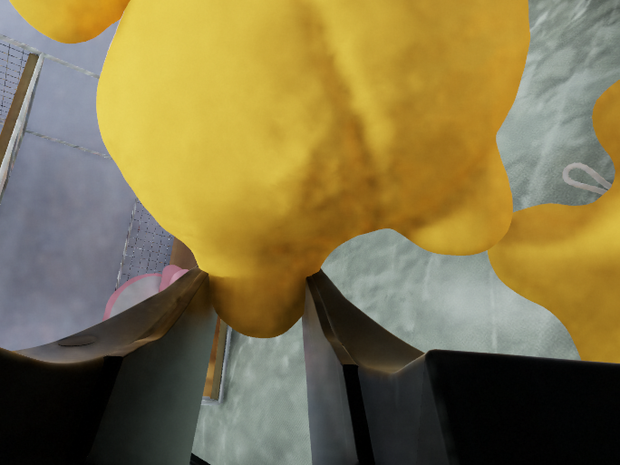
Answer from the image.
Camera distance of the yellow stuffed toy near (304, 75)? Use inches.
3.0 in.
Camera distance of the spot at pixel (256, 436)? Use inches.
14.7 in.
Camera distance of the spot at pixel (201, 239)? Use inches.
4.2 in.
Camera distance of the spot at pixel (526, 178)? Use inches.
9.4 in.
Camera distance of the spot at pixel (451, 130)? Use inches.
3.4 in.
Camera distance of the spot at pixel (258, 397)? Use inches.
15.1 in.
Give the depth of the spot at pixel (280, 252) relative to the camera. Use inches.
4.5 in.
